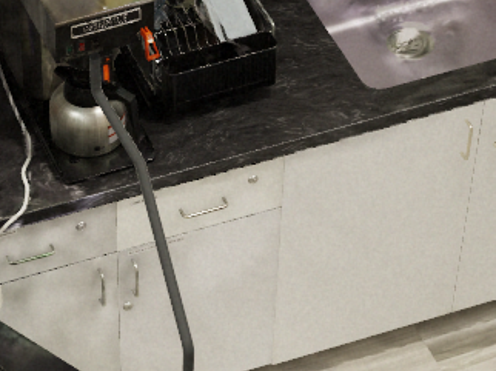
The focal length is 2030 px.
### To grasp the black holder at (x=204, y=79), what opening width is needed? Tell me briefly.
Something like 0.12 meters.

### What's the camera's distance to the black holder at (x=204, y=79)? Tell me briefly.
Looks like 4.38 meters.

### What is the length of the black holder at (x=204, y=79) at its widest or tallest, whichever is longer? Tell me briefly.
It comes to about 0.26 meters.

